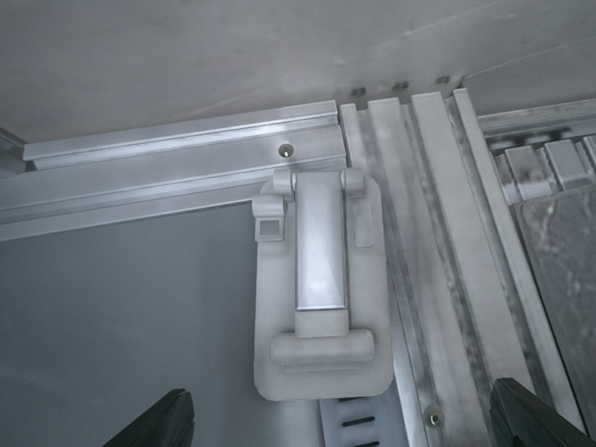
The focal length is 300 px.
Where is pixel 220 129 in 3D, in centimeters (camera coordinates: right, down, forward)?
(-4.5, -5.8, 19.8)

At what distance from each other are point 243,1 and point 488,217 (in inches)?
6.86

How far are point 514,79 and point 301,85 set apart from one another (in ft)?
0.519

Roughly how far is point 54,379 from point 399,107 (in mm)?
242

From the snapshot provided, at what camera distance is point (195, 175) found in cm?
19.0

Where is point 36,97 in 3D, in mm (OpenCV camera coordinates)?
(-132, -66, 183)

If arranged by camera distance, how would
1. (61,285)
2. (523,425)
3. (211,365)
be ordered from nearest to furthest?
(523,425) < (211,365) < (61,285)

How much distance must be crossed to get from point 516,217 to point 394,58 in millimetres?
121

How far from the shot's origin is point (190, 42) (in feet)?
0.520

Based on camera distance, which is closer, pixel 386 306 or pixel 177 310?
pixel 386 306

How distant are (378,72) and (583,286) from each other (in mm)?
175

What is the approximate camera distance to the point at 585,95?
8.75 inches

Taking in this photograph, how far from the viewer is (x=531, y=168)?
0.608 ft

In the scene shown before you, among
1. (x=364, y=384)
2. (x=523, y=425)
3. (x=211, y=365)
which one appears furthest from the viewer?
(x=211, y=365)

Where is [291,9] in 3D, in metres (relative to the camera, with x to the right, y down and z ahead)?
(-0.001, -0.101, 0.145)

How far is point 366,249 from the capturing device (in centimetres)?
15.2

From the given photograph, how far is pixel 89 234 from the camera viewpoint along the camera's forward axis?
0.191 meters

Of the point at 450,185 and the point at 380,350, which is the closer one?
the point at 380,350

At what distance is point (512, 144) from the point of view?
8.42 inches

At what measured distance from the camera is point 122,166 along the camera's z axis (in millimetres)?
198

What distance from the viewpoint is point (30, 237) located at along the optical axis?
0.194 metres

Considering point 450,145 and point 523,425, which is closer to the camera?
point 523,425

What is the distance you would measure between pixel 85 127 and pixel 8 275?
9.1 centimetres
